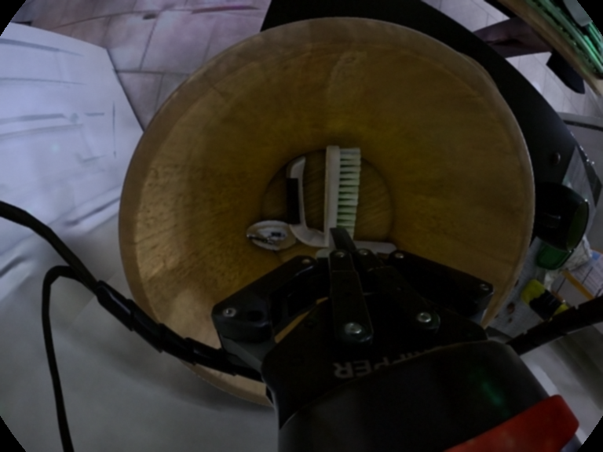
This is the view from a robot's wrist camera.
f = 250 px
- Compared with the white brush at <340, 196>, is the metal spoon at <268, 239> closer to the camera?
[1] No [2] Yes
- [1]
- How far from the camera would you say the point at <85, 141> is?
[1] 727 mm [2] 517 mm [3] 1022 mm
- [2]
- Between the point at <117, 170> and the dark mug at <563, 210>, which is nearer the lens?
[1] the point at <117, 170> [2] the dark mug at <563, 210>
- [2]
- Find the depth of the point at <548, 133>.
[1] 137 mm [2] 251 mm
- [2]
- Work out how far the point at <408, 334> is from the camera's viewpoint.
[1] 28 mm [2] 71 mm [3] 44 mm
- [2]
